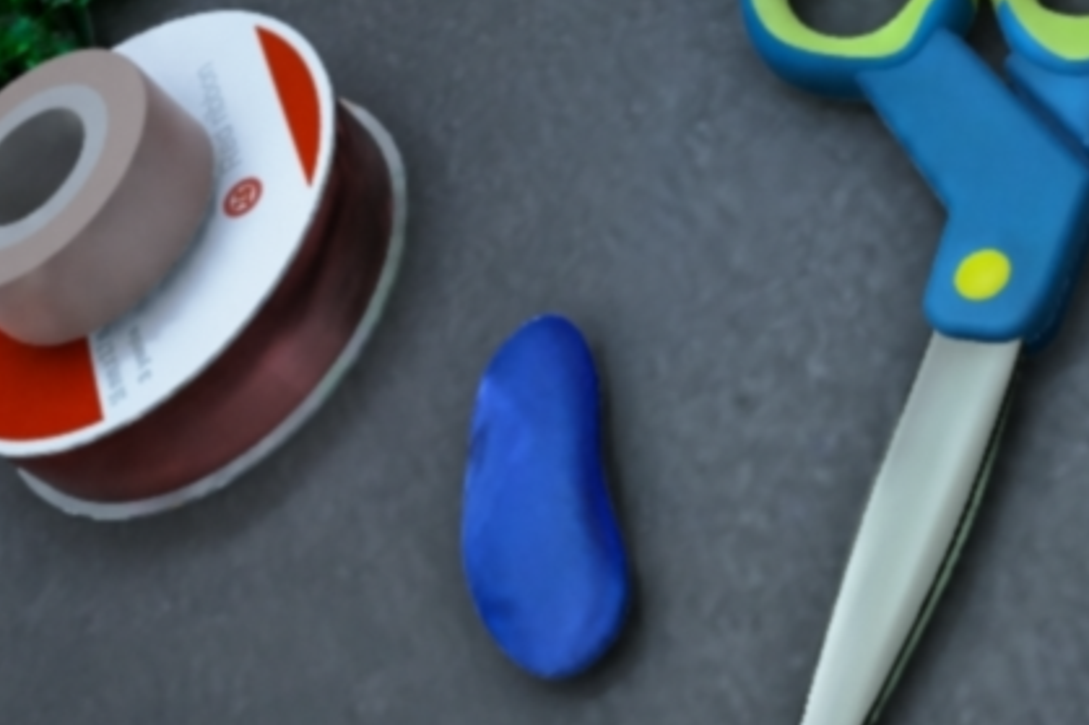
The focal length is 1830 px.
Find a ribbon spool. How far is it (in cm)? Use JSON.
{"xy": [206, 401], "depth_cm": 32.3}
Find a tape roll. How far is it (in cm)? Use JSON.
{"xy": [50, 183], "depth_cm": 34.8}
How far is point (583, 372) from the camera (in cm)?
30.3
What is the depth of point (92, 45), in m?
0.412
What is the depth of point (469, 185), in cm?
34.8
